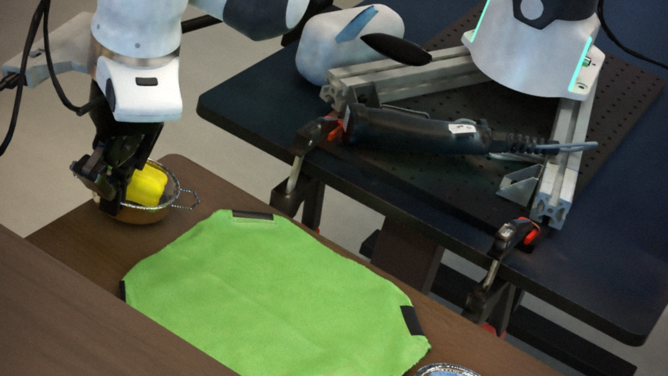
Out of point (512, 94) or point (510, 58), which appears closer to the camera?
point (510, 58)

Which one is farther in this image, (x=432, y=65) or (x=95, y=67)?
(x=432, y=65)

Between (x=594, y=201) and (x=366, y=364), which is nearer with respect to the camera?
(x=366, y=364)

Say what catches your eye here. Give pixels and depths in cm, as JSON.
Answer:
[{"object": "black cylindrical handle", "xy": [355, 130], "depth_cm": 159.0}, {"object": "grey cable", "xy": [592, 145], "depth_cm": 164.3}]

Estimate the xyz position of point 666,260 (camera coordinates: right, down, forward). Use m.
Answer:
(0.399, 0.087, 1.616)

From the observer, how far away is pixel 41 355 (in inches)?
42.61

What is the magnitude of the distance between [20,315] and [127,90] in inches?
10.07

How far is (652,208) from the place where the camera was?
171.1 cm

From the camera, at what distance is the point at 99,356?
109.8 centimetres

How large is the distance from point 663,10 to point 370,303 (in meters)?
1.069

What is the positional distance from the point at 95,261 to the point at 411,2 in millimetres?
821

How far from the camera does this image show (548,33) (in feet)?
5.571

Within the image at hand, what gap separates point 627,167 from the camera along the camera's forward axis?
5.859ft

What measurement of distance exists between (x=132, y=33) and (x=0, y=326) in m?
0.315

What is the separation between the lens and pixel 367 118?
158.6 cm

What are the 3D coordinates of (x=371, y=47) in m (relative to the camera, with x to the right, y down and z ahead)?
(0.046, -0.175, 1.670)

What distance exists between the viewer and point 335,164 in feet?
5.257

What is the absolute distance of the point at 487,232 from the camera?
1.561 m
